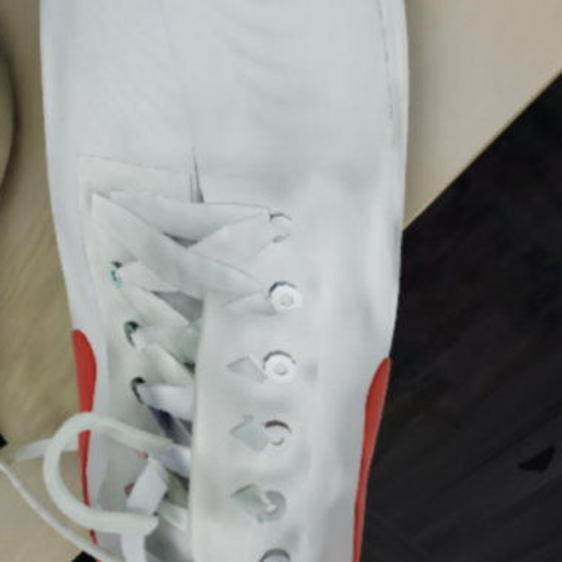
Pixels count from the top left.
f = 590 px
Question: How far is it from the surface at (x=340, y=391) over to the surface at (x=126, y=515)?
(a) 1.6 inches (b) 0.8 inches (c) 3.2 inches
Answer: a

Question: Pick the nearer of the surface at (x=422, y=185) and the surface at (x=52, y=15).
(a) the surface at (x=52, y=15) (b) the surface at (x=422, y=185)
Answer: a

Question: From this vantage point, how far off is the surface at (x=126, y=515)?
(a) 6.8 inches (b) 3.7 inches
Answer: b

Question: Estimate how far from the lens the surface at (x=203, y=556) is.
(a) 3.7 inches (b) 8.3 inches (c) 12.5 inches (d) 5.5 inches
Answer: a

